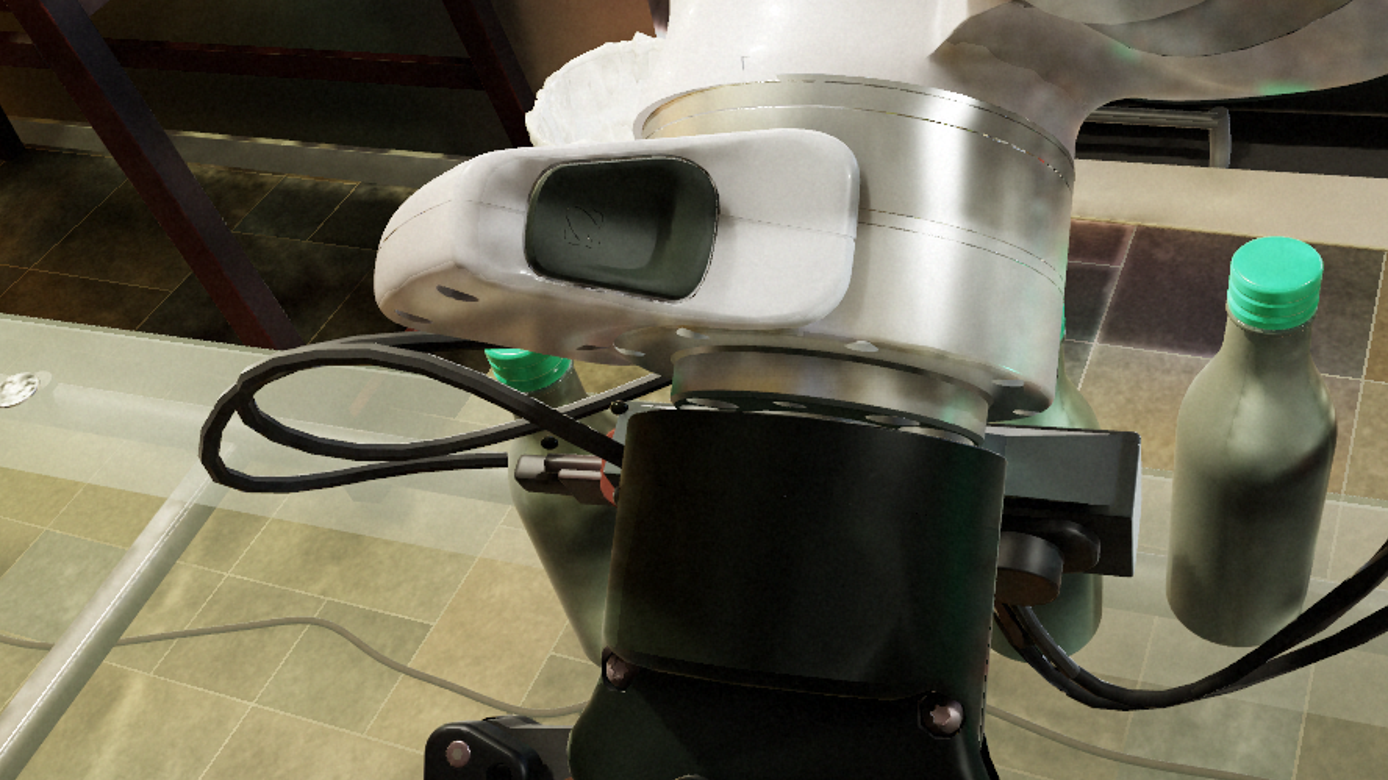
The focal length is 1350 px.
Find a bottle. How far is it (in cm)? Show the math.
Location: (1262, 560)
Endpoints: (1174, 470), (1328, 481)
Size in the image = sqrt((1328 - 1174)^2 + (481 - 470)^2) = 154 px
Physical size ≈ 4.8 cm
Depth = focal length * physical size / size in the image = 1350 * 4.8 / 154 = 42.1 cm
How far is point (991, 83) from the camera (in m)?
0.238
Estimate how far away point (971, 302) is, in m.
0.233
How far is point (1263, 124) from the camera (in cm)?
192.3
